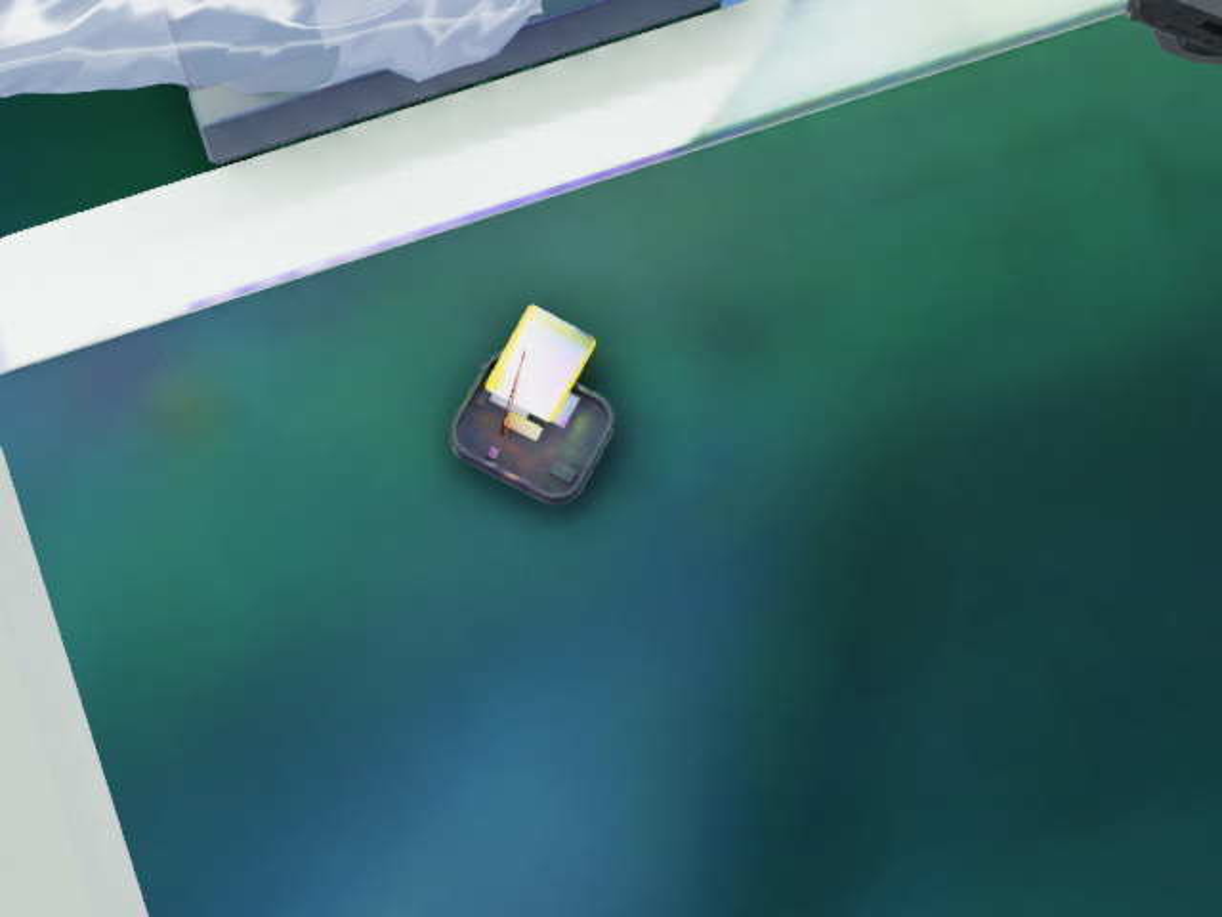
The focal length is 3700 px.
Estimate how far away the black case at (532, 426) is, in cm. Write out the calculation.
Real size: about 5.9 cm
Opposite edges: (503, 481), (584, 332)
Size in the image = sqrt((584 - 503)^2 + (481 - 332)^2) = 170 px
Distance = focal length * real size / size in the image = 3700 * 5.9 / 170 = 128.4 cm
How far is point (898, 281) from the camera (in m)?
1.312
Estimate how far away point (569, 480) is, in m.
1.283
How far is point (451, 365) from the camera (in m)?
1.303
